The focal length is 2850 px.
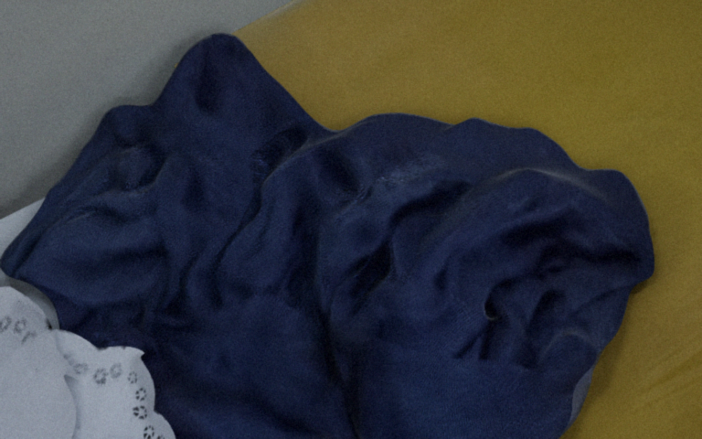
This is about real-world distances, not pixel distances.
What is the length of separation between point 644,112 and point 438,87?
19.0cm

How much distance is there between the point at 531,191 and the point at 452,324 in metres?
0.150

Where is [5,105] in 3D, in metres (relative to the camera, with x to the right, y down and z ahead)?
(-0.310, -0.102, 2.553)

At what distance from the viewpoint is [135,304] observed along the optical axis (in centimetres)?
243.9

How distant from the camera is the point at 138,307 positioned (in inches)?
95.92

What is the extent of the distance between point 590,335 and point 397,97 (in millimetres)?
359

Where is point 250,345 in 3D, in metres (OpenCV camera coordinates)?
(-0.084, 0.106, 2.394)

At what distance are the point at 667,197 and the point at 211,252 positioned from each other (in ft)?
1.309

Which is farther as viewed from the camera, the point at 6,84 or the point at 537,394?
the point at 6,84

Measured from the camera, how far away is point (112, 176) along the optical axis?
2526 mm

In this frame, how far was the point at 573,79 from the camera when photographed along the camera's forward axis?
8.398ft

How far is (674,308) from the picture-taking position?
2.403 metres

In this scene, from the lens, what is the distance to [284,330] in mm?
2393

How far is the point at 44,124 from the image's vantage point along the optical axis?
259.9 cm

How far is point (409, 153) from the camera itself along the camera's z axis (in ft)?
8.104

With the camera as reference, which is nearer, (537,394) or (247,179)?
(537,394)

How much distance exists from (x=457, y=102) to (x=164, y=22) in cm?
27.7

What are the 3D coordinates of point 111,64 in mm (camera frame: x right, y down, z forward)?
(-217, -141, 2590)

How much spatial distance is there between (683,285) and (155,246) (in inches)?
17.81

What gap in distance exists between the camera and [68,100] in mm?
2593
